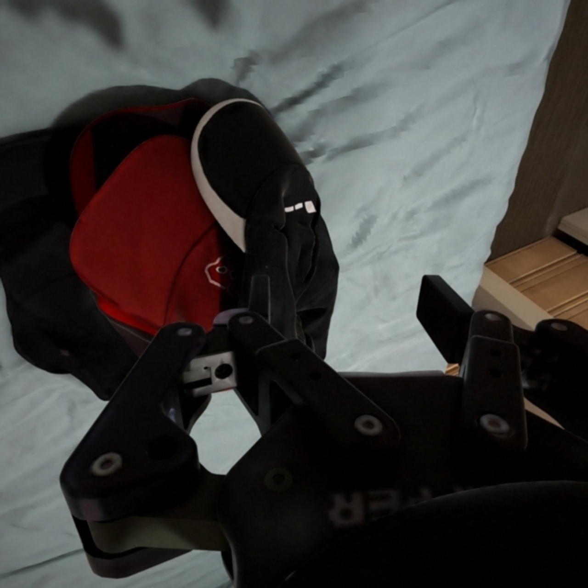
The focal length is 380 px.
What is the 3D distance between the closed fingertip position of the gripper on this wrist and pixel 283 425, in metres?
0.099

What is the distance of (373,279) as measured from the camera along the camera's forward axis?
0.597 m

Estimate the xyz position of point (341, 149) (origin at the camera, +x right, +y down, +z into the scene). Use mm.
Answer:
(51, -159, 411)

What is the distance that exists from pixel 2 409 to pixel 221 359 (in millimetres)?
488

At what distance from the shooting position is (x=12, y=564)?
63.8 cm

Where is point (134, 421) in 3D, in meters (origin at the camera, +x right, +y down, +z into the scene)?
(-0.034, 0.027, 0.080)

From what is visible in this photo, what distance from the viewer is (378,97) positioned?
38.2 centimetres

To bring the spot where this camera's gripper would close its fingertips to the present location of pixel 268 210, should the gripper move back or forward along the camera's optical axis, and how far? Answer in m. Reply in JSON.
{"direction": "forward", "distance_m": 0.104}

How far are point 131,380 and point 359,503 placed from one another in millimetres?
59

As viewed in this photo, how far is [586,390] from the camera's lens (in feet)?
0.374

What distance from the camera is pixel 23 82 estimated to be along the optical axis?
0.262 meters

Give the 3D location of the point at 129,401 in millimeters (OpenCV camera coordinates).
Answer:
(-37, 24, 85)

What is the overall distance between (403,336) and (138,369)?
2.210 feet

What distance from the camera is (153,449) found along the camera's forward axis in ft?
0.249

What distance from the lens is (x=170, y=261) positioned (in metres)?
0.280

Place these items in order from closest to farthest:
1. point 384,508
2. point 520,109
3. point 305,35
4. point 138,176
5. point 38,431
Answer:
point 384,508
point 138,176
point 305,35
point 520,109
point 38,431

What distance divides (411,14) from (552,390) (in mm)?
356

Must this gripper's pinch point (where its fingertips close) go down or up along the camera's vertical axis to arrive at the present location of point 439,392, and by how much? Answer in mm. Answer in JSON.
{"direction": "down", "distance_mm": 26}

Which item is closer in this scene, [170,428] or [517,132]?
[170,428]

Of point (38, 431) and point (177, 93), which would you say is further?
point (38, 431)

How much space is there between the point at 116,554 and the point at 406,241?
557mm

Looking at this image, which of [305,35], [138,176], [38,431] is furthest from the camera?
[38,431]

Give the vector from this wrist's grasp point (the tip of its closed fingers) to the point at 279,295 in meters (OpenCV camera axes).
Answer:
(-0.032, 0.003, 0.101)

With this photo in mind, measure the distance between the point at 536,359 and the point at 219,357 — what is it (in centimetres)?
9.9

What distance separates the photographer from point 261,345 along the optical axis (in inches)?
4.15

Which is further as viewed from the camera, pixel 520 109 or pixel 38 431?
pixel 38 431

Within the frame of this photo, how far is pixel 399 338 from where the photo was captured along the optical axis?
0.719m
